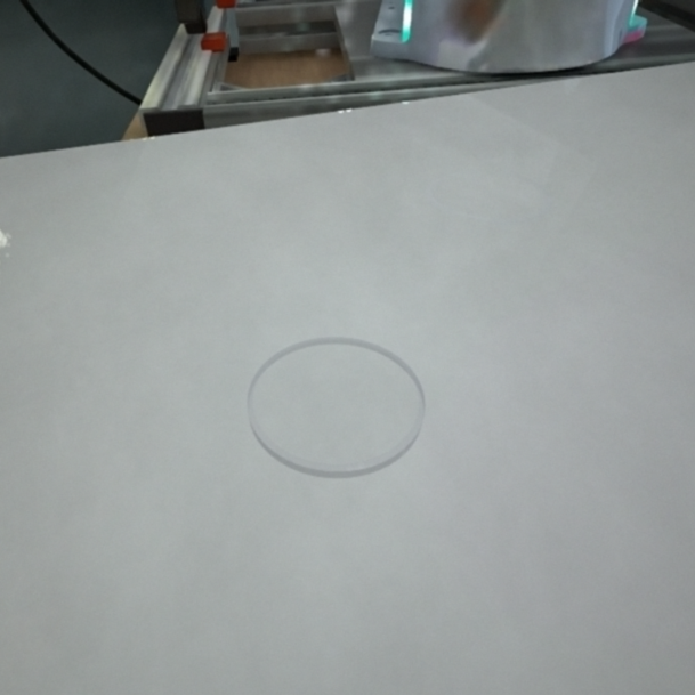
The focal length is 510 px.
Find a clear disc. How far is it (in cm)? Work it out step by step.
Location: (363, 406)
Edges: (247, 407), (424, 407)
Apparent span = 424 − 247 = 177 px
Actual span ≈ 2.7 cm
Distance = focal length × actual span ÷ apparent span = 510 × 2.7 ÷ 177 = 7.8 cm
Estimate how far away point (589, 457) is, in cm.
7.3
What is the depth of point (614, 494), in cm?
6.9
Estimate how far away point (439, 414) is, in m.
0.080
